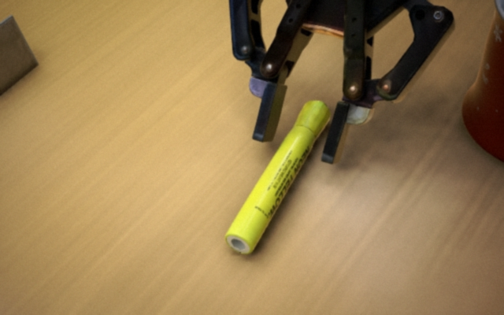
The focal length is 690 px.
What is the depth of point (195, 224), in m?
0.400
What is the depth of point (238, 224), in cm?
37.8
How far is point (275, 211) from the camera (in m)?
0.395
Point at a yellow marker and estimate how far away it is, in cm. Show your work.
Pixel: (263, 191)
Edge pixels: (257, 181), (283, 196)
Size in the image = √((283 - 257)² + (196 - 181)²) = 30 px
Actual size ≈ 1.7 cm
Depth = focal length · actual size / size in the image = 690 · 1.7 / 30 = 39.1 cm
